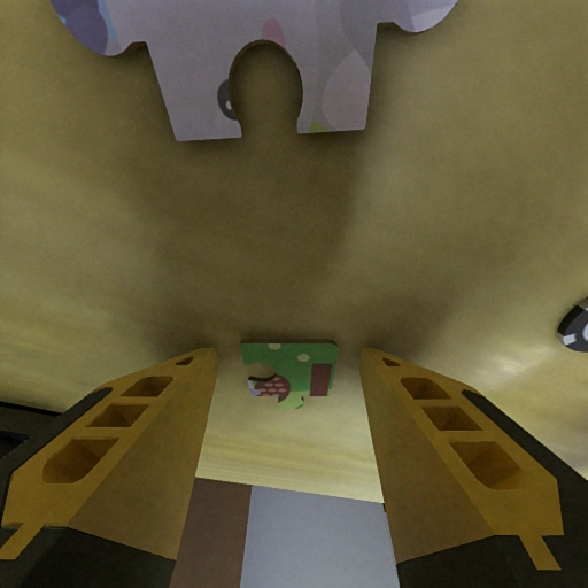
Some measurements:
[request] Please verify whether the lens is less than 40 mm from the point at x=242, y=264. (yes/no)
[reply] no
[request] Range to the point at x=493, y=561? Tell me briefly.
[reply] The camera is 35 mm from the point at x=493, y=561.
[request] Estimate the true distance between the point at x=569, y=361 and the point at x=565, y=299. Tell me briefly.
[reply] Just about 46 mm.
[request] how far the point at x=493, y=561 from the point at x=301, y=153
Tell me briefly.
[reply] ~84 mm
[request] Say the depth of the point at x=301, y=153. Tell me briefly.
[reply] Depth: 54 mm.
